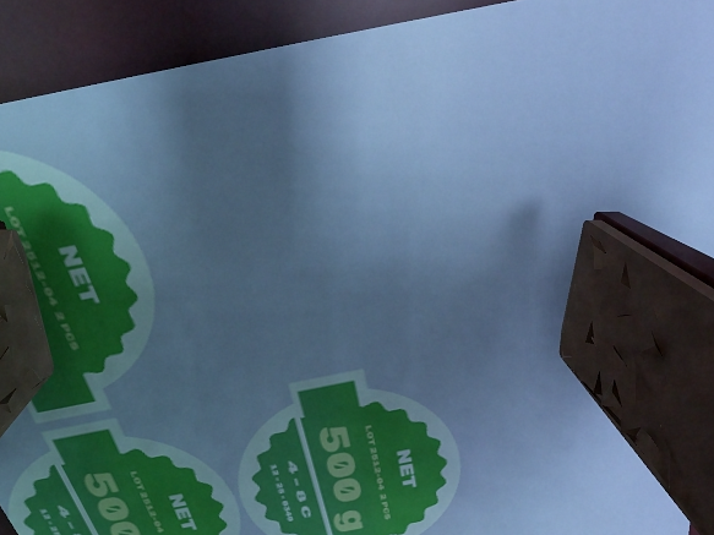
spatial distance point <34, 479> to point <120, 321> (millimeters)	45
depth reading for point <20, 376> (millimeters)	66
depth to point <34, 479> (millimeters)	109
